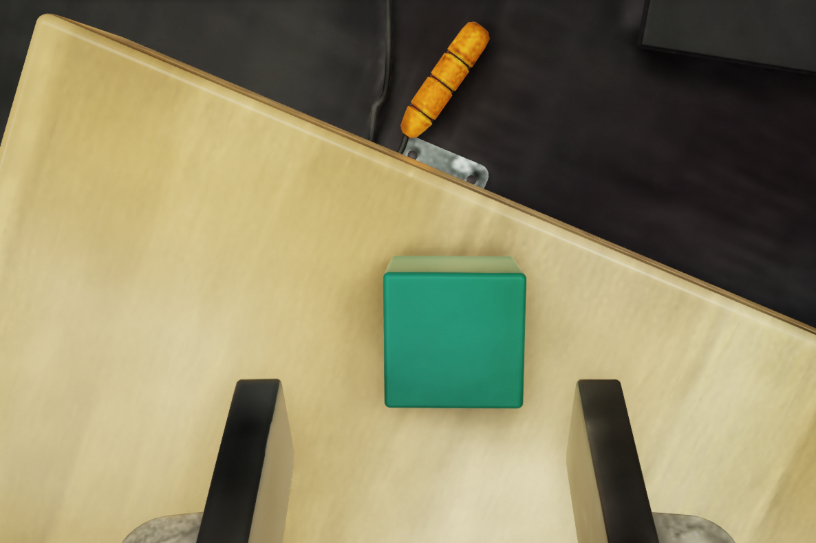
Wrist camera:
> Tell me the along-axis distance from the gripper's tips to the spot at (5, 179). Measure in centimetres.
4.5 cm along the approach axis.
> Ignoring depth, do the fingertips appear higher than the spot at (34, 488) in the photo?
Yes.
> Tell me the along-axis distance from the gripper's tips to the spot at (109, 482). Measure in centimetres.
1.4 cm along the approach axis.
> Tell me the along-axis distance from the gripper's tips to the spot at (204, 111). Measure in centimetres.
5.2 cm along the approach axis.
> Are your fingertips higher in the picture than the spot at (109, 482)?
Yes.
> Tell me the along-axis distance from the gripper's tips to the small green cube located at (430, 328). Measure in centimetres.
1.0 cm along the approach axis.
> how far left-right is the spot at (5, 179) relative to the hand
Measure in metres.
Something like 0.087 m to the left.
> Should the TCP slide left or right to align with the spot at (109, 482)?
From what I can see, left.
